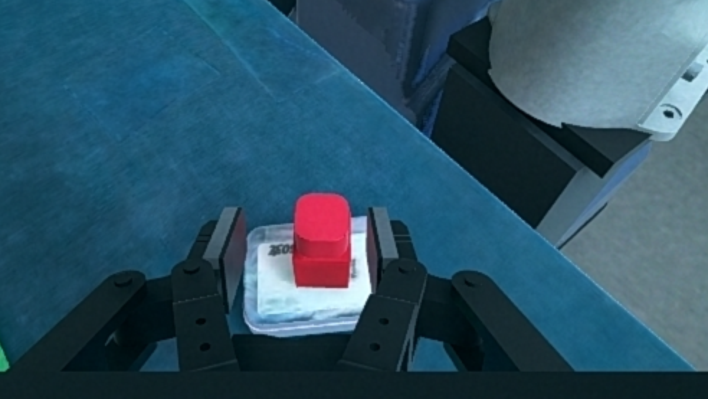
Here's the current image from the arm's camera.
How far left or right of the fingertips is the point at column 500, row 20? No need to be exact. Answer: right 15 centimeters
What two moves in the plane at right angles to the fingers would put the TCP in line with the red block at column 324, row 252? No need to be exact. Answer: right 1 centimeter; down 5 centimeters
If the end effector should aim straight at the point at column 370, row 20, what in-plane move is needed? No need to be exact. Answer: right 5 centimeters; up 3 centimeters
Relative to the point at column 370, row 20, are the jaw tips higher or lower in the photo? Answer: lower
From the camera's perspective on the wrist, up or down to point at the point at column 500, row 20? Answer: up
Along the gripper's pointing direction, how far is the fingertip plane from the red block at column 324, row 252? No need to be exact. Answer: 6 centimeters
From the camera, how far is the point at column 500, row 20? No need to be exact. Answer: 42 centimeters
